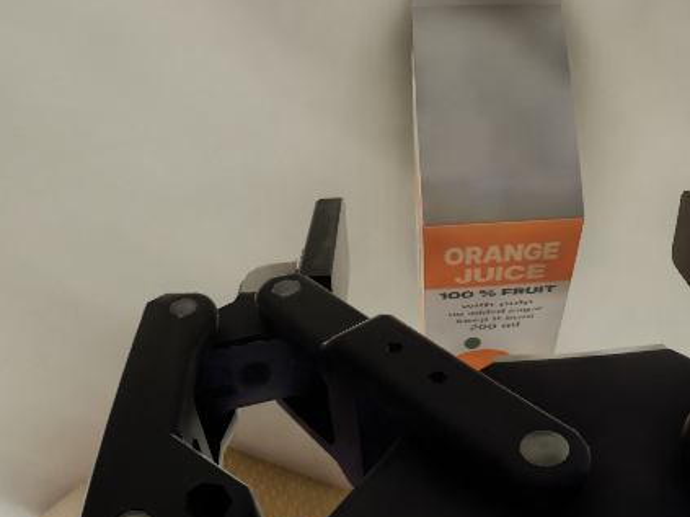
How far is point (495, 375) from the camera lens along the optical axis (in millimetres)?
95

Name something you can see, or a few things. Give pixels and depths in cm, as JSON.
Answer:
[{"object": "toy juice carton", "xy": [495, 207], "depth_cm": 13.9}]

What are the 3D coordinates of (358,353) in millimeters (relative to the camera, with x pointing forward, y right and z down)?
(90, 2, 14)

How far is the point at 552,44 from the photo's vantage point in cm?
14.0

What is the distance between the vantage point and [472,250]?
14.5 cm

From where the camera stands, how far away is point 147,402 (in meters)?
0.090

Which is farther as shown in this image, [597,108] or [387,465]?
[597,108]

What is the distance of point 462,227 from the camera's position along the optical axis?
140 mm

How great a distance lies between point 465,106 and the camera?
0.141 meters

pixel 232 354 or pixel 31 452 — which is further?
pixel 31 452

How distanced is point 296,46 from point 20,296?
0.153m

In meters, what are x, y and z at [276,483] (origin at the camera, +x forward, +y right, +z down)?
(0.303, -0.036, 0.112)

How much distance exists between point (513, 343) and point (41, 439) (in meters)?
0.268

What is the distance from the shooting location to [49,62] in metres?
0.158

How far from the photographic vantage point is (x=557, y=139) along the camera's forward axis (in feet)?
0.454

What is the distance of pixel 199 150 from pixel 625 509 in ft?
0.482

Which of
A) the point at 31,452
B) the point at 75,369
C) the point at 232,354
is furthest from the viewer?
the point at 31,452

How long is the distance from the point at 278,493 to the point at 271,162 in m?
0.186
